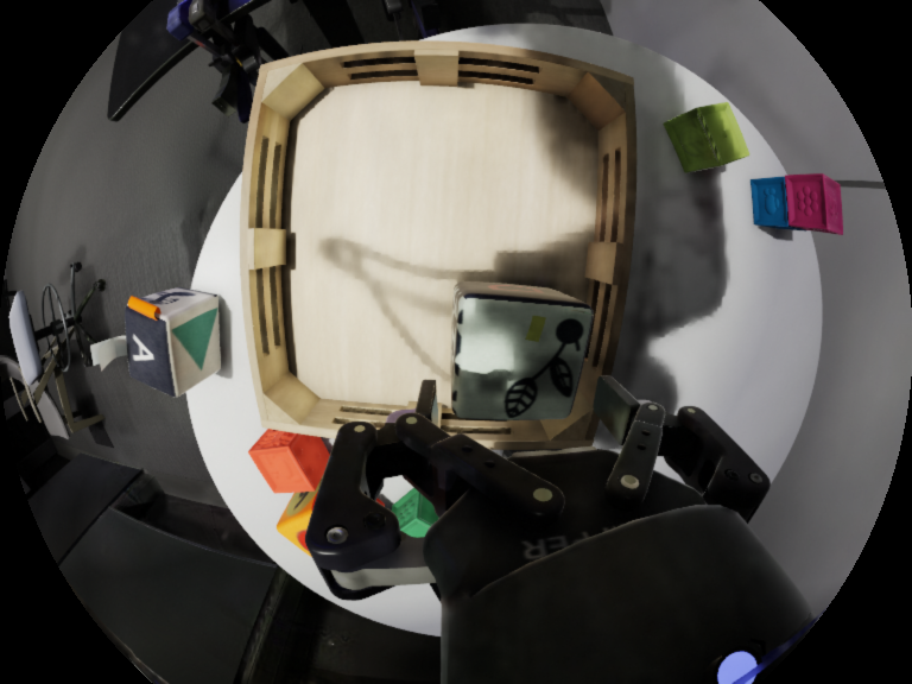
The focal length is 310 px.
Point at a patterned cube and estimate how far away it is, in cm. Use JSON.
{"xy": [527, 344], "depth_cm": 17.7}
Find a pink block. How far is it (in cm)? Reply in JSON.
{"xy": [791, 220], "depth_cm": 17.0}
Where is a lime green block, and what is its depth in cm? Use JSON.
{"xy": [698, 132], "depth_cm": 16.9}
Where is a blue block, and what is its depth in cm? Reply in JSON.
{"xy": [764, 203], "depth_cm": 20.3}
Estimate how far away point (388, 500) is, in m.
0.320
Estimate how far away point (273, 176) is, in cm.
20.4
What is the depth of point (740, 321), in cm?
26.1
